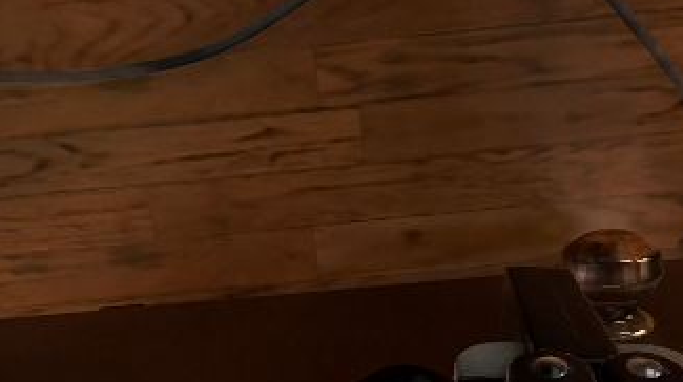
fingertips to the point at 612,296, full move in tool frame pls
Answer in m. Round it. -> 0.03 m to the right / 0.02 m down / 0.05 m forward
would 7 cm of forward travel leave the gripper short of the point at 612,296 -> No
